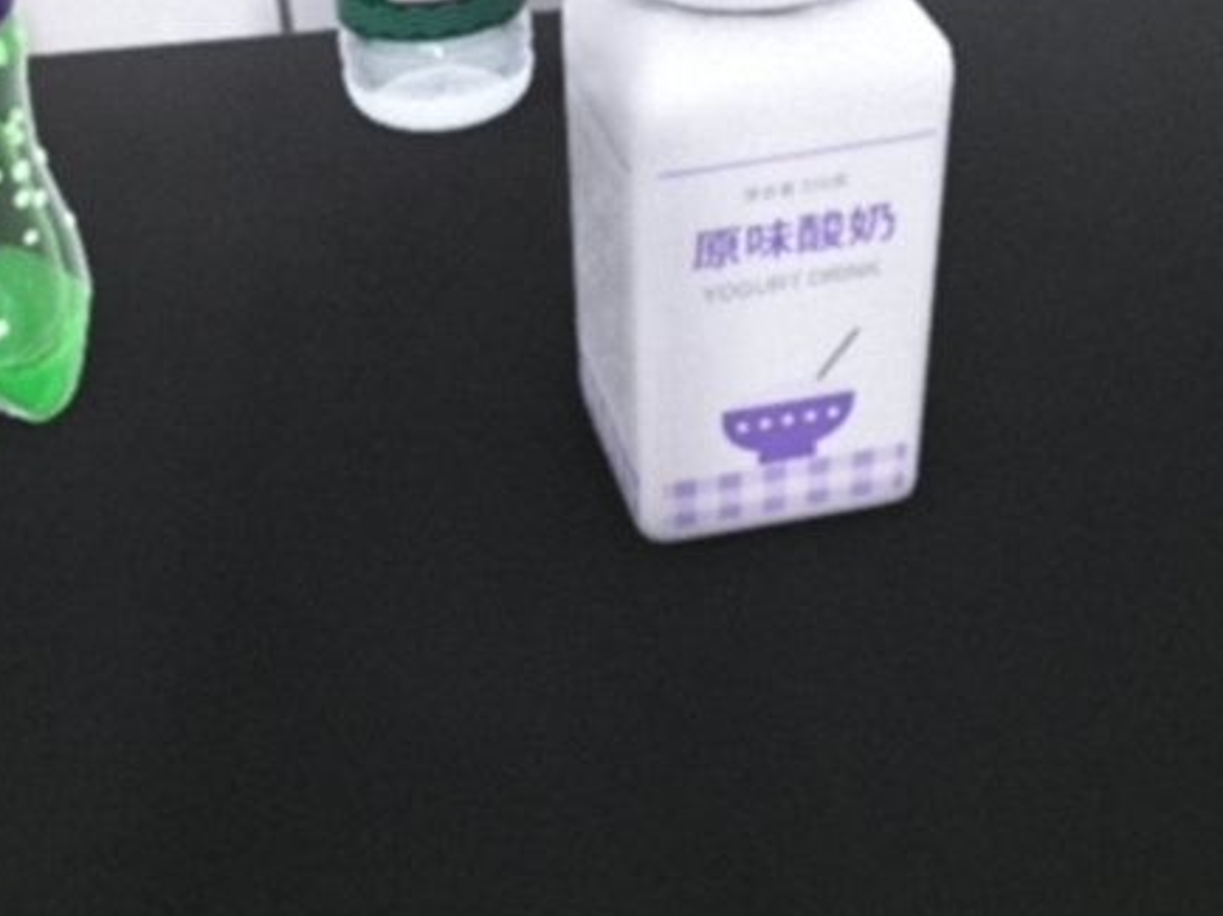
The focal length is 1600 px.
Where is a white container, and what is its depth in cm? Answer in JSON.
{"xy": [725, 162], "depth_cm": 27.1}
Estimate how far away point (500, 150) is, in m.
0.462
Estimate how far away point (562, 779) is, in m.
0.270
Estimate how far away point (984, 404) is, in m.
0.343
